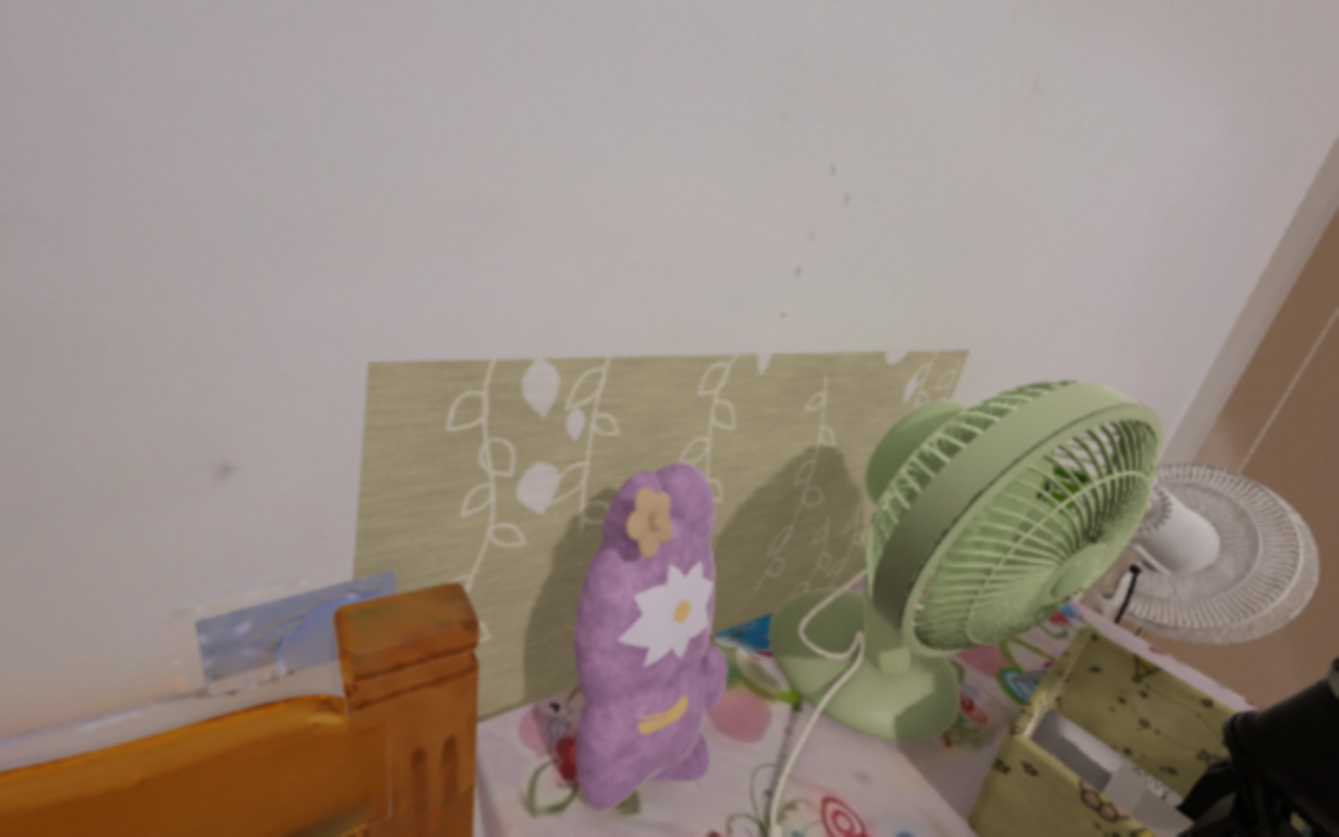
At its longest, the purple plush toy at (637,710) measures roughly 21.7 cm.
